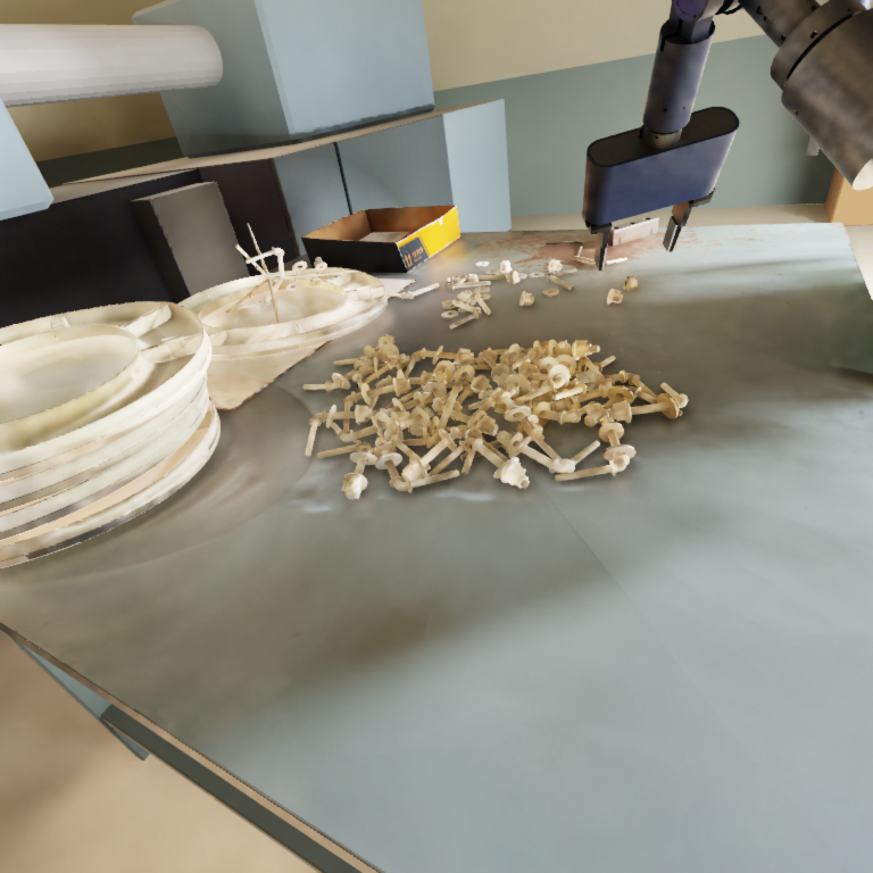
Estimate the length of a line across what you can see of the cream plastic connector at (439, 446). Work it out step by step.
Real span ≈ 8.6 cm
Edges: (401, 475), (468, 426)
Span in pixels = √((468 − 401)² + (475 − 426)²) = 83 px
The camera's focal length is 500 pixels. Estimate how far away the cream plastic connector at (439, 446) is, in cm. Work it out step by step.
Depth = focal length × real span / span in pixels = 500 × 8.6 / 83 = 51.8 cm
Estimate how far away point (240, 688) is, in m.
0.34
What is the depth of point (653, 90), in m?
0.50
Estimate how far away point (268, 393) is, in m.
0.70
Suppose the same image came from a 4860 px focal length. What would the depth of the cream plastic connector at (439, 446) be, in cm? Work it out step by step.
Depth = focal length × real span / span in pixels = 4860 × 8.6 / 83 = 503.6 cm
